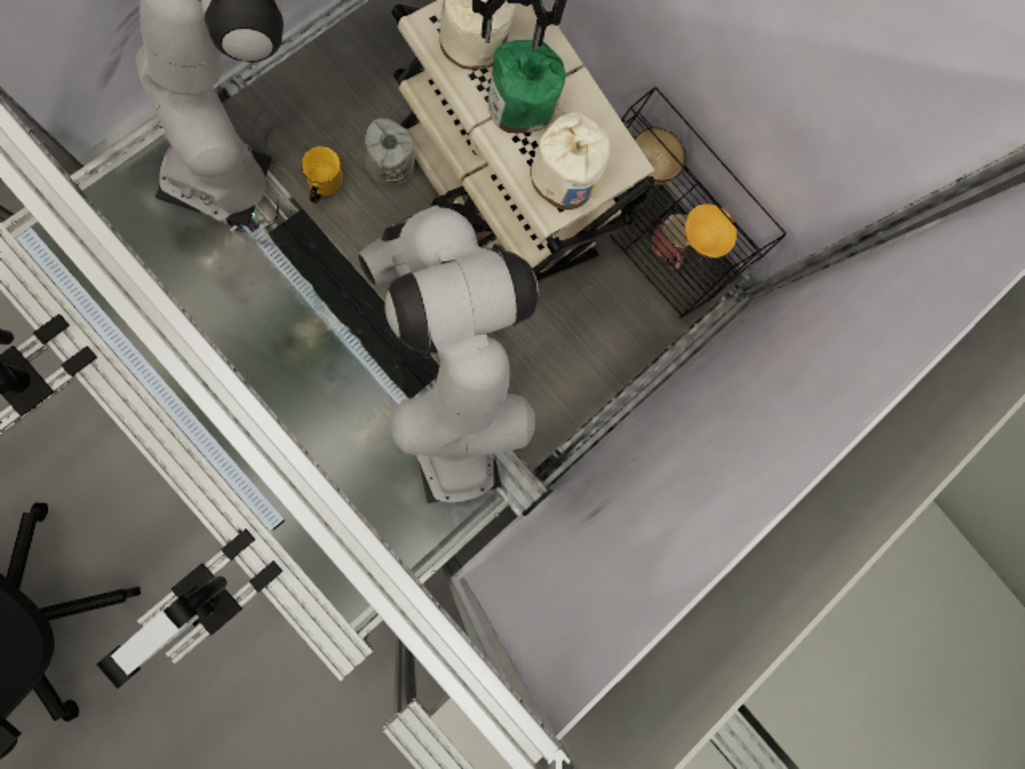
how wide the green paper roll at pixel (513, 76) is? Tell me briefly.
0.12 m
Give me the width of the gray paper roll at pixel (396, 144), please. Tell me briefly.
roughly 0.11 m
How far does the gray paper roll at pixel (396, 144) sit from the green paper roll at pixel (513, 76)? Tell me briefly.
approx 0.49 m
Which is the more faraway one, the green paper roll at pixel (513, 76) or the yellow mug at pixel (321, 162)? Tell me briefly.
The yellow mug, I'd say.
